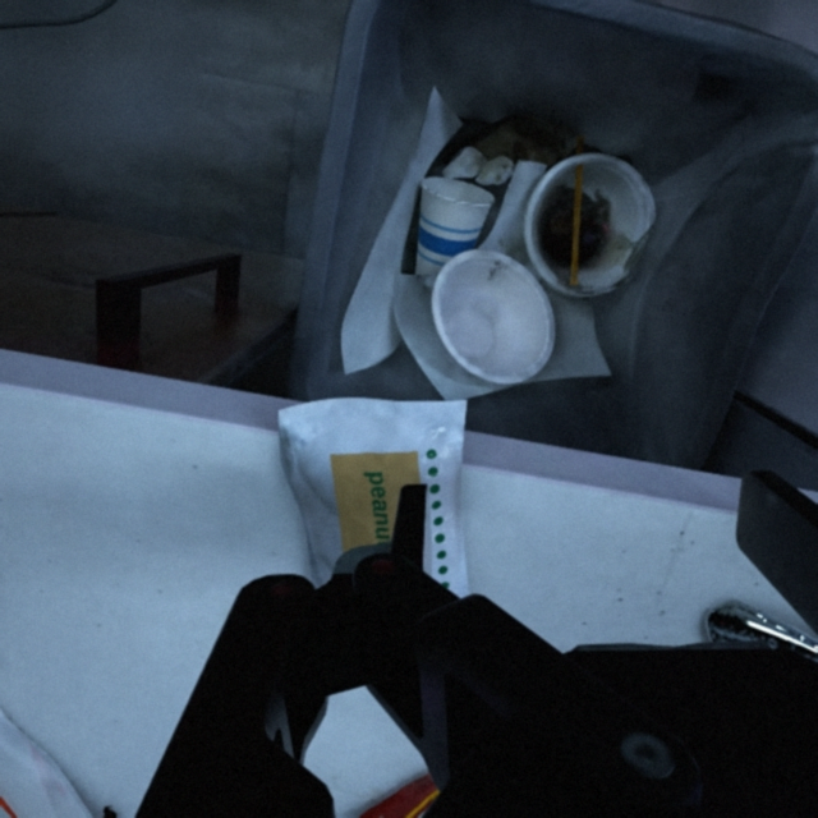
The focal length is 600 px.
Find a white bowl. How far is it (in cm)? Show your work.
Location: (497, 336)
Opposite edges: (443, 267), (543, 366)
Size in the image = sqrt((543 - 443)^2 + (366 - 267)^2) = 141 px
Physical size: about 15.4 cm
Distance = focal length * physical size / size in the image = 600 * 15.4 / 141 = 65.5 cm
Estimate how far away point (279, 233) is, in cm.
103.9
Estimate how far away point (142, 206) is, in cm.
103.5
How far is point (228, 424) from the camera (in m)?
0.224
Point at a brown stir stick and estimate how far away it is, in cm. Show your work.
Location: (575, 223)
Opposite edges: (573, 284), (579, 165)
Size in the image = sqrt((579 - 573)^2 + (284 - 165)^2) = 119 px
Physical size: about 13.1 cm
Distance = focal length * physical size / size in the image = 600 * 13.1 / 119 = 66.1 cm
